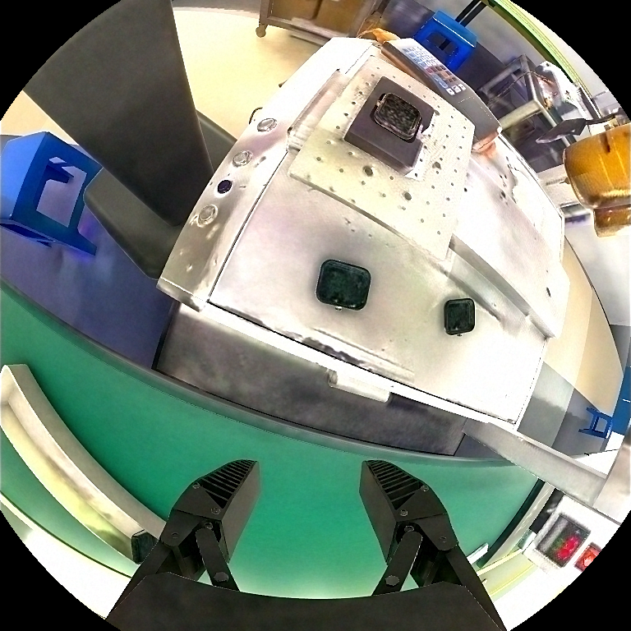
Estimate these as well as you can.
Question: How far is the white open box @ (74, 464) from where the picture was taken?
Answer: 116 millimeters from the camera.

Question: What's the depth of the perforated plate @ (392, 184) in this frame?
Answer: The camera is 183 millimeters from the perforated plate @ (392, 184).

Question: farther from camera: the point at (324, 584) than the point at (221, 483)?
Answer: Yes

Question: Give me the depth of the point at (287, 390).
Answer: The depth is 326 millimeters.

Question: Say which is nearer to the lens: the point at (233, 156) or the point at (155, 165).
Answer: The point at (233, 156) is closer to the camera.

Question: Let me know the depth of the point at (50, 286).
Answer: It's roughly 673 millimeters from the lens.

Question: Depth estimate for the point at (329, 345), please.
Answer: About 224 millimeters from the camera.

